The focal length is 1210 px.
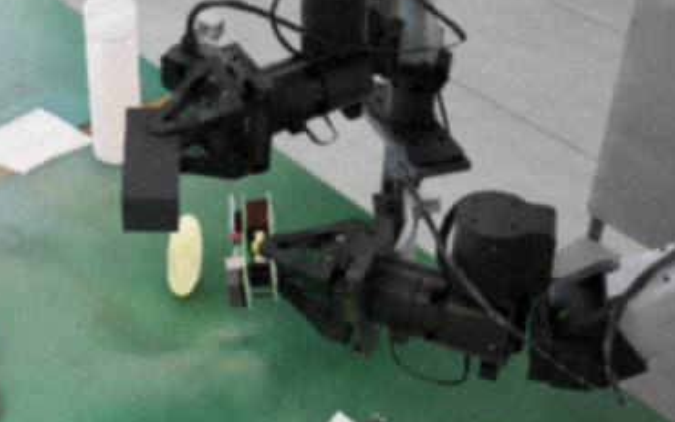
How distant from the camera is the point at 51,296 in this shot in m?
1.303

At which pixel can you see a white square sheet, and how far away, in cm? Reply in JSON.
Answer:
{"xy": [44, 145], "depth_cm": 153.6}

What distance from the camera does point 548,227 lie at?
0.853m

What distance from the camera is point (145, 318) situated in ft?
4.220

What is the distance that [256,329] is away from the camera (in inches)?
50.62

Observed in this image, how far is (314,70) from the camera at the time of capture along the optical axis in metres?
1.020

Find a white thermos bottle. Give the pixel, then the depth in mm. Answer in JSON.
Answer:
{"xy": [108, 110], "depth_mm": 1468}

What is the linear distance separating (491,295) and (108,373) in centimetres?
49.6

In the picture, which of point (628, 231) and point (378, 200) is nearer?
point (378, 200)

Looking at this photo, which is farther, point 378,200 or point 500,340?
point 378,200

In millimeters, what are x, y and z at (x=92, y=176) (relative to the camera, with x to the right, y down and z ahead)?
(-307, -43, 1493)

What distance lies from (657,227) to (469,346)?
992mm

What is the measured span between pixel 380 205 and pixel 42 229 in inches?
22.01

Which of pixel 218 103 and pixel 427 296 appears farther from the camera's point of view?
pixel 218 103

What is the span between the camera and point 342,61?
3.358ft

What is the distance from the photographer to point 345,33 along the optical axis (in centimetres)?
98.6

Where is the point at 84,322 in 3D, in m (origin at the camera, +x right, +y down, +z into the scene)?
(-0.269, 0.119, 1.274)

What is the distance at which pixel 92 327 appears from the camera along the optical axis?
4.161ft

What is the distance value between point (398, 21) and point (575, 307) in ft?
1.073
